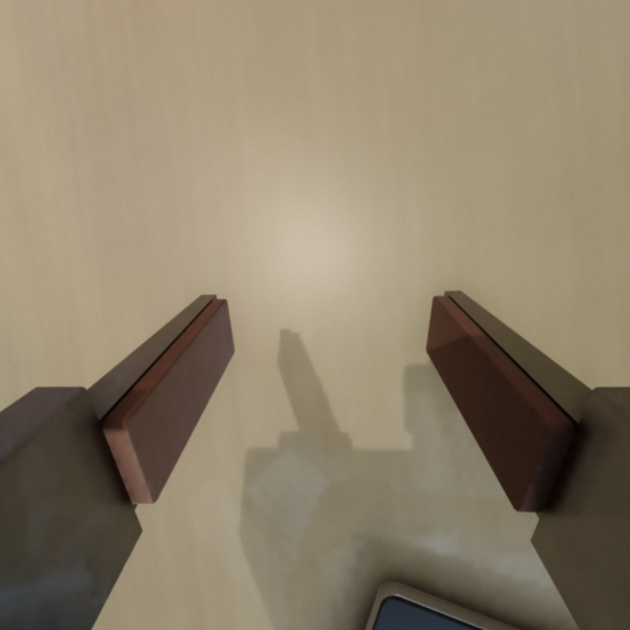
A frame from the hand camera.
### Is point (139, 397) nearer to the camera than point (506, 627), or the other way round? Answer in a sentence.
In the depth comparison of point (506, 627) and point (139, 397), the closer one is point (139, 397).

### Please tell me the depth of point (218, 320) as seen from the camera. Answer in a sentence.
The distance from the camera to point (218, 320) is 7.5 centimeters.

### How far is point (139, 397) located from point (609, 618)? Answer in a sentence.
The segment joining point (139, 397) and point (609, 618) has a length of 5.8 centimeters.

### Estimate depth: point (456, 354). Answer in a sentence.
Point (456, 354) appears at a camera distance of 6.5 centimeters.

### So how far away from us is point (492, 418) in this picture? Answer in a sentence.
Point (492, 418) has a depth from the camera of 5.0 centimeters.

